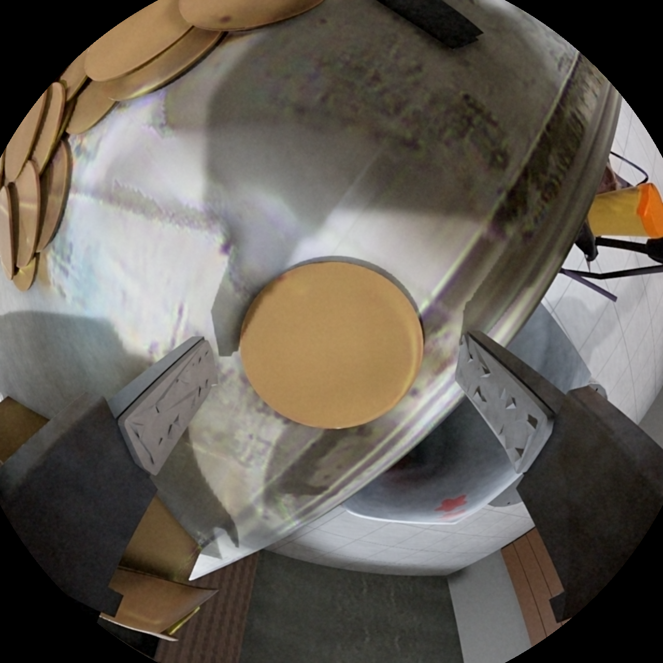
- depth of the tan disc located at (344, 318)
(Unit: centimetres) Format: JSON
- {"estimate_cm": 7.3}
- Can you tell if the yellow container located at (599, 218) is closer to the camera than the spot at pixel (295, 356)? Format: JSON
- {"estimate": false}
- Tell me how far into the scene the spot at pixel (140, 219) sits, measured from the camera. (Unit: centimetres) Format: JSON
- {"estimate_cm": 6.4}
- dist the yellow container located at (599, 218) to the tan disc located at (344, 318)? (Unit: centimetres) Format: JSON
- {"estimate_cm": 69.8}
- How much extra distance from the camera does the spot at pixel (462, 411) have compared with the spot at pixel (312, 322)? (Unit: centimetres) Format: JSON
- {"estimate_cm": 17.4}
- What is the direct line distance between the spot at pixel (260, 335) and the spot at pixel (312, 322)? (Unit: centimetres) Format: JSON
- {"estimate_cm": 1.6}
